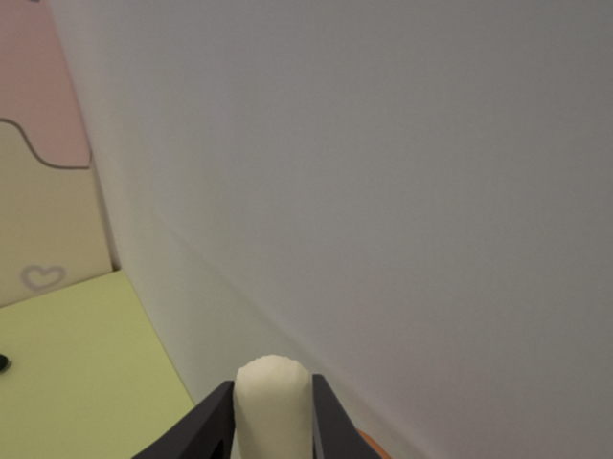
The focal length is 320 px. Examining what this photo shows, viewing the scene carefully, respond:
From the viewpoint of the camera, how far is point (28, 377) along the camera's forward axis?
0.39 m

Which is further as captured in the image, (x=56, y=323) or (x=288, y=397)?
(x=56, y=323)

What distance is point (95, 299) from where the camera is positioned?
20.91 inches

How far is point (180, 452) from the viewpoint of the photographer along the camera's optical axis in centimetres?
5.8

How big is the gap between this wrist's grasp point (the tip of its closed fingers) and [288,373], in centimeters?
1.2

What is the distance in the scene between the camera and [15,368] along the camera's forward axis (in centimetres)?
40.4

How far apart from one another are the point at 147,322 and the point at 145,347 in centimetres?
5.4

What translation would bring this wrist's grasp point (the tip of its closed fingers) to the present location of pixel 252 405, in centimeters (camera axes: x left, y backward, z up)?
(0.5, 0.6, 0.0)

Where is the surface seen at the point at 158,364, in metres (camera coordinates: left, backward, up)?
(0.189, -0.406, -0.173)

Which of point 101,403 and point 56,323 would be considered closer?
point 101,403

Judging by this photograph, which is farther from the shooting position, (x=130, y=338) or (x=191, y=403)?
(x=130, y=338)

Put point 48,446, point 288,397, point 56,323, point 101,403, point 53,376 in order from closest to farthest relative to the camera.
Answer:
point 288,397, point 48,446, point 101,403, point 53,376, point 56,323

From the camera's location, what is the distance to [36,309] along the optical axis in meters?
0.51

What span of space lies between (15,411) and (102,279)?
0.870ft

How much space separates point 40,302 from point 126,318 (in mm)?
171

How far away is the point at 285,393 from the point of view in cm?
8.8

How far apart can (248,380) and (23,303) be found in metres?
0.63

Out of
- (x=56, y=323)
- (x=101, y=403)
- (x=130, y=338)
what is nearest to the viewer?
(x=101, y=403)

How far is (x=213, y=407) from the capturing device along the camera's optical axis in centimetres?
7.6

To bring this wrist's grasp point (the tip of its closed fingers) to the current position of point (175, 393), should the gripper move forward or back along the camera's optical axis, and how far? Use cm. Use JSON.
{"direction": "forward", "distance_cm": 27.2}

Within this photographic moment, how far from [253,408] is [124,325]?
0.47 meters

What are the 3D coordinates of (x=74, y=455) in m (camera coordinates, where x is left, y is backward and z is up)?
(0.225, -0.308, -0.219)

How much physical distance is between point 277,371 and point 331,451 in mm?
37

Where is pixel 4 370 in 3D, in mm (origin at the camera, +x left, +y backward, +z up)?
(382, -401, -178)

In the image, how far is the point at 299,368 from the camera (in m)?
0.09

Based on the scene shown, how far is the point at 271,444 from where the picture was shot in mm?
93
